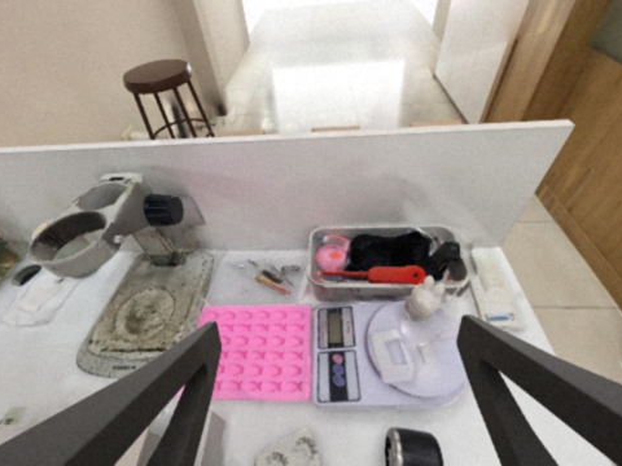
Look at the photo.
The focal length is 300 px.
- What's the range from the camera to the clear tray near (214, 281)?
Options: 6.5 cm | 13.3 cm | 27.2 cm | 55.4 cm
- 55.4 cm
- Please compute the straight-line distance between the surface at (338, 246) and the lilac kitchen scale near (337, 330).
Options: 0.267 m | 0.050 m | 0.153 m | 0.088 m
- 0.153 m
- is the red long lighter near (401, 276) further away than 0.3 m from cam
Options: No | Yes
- Yes
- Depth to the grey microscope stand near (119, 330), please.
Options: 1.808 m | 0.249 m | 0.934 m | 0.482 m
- 0.482 m
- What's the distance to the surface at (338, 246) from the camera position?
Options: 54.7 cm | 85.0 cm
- 54.7 cm
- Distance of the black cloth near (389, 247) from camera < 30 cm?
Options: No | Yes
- No
